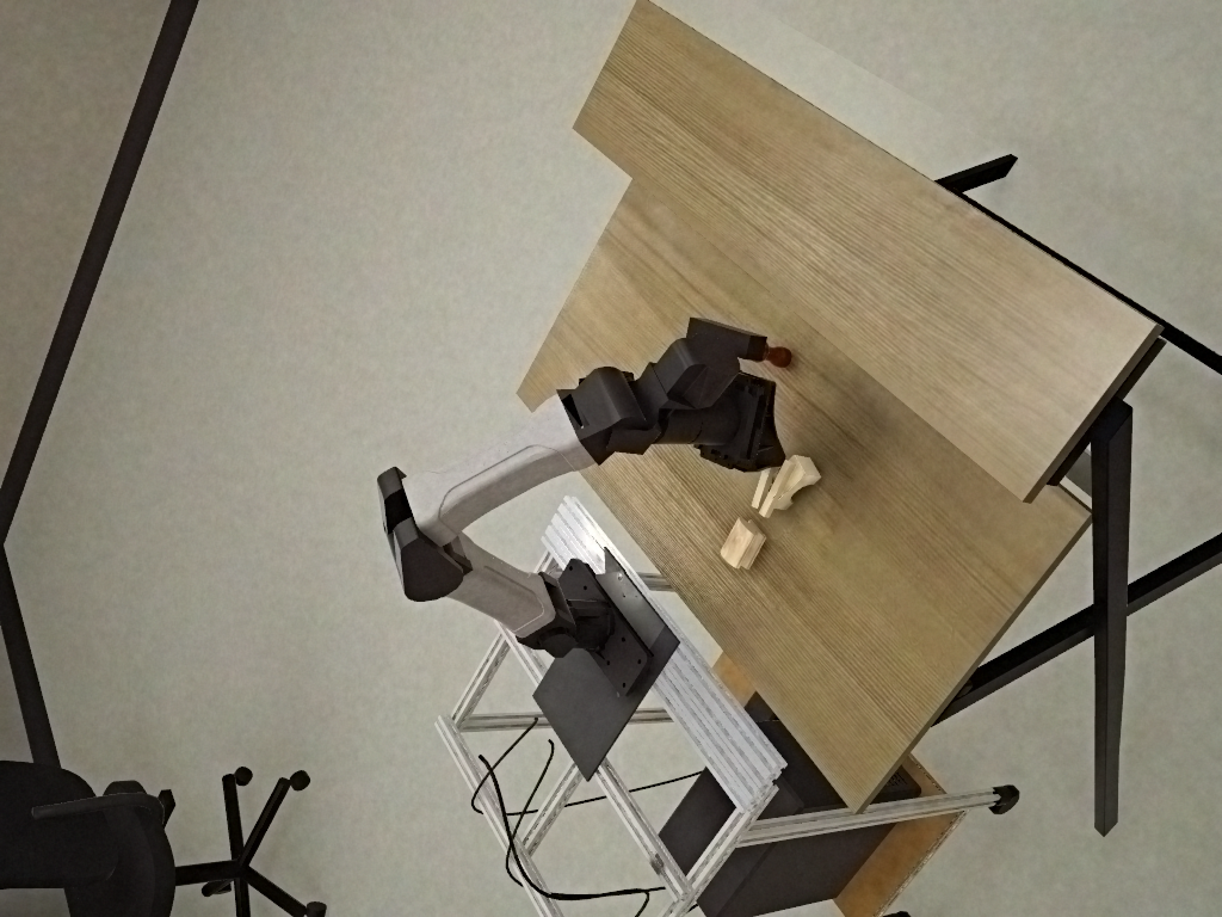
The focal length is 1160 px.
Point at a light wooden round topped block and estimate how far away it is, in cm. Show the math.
Position in the image: (751, 536)
Endpoints: (731, 565), (755, 522)
Apparent size = sqrt((755 - 731)^2 + (565 - 522)^2) = 49 px
Physical size: about 5.8 cm
Depth = focal length * physical size / apparent size = 1160 * 5.8 / 49 = 137.3 cm
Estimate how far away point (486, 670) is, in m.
1.74
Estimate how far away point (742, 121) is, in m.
1.28
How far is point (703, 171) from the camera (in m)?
1.32
